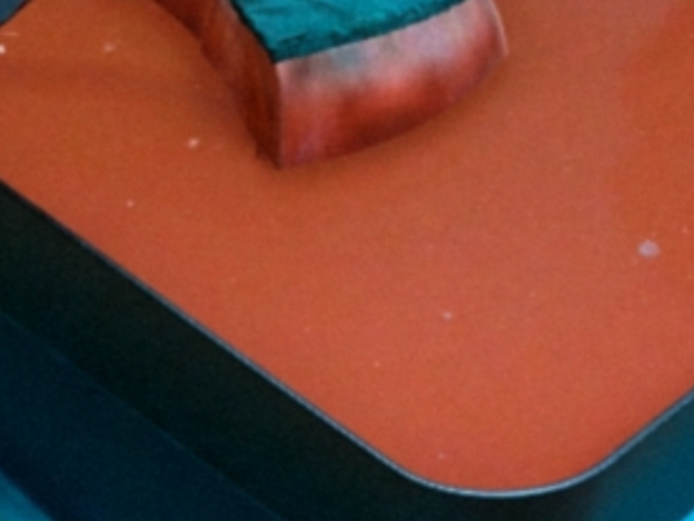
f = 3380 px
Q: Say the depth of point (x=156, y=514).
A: 600 millimeters.
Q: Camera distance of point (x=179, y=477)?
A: 606 millimeters.
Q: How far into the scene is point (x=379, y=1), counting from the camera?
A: 606 millimeters.
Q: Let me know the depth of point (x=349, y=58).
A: 601 millimeters.
